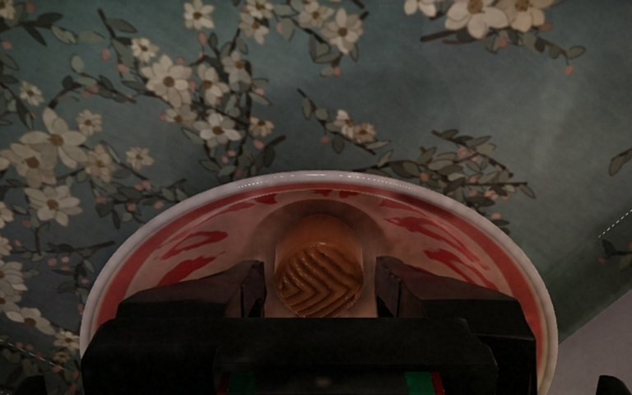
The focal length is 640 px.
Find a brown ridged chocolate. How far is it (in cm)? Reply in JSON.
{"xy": [332, 253], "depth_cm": 19.2}
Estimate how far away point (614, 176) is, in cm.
20.5
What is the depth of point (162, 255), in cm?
16.2
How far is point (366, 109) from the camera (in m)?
0.190
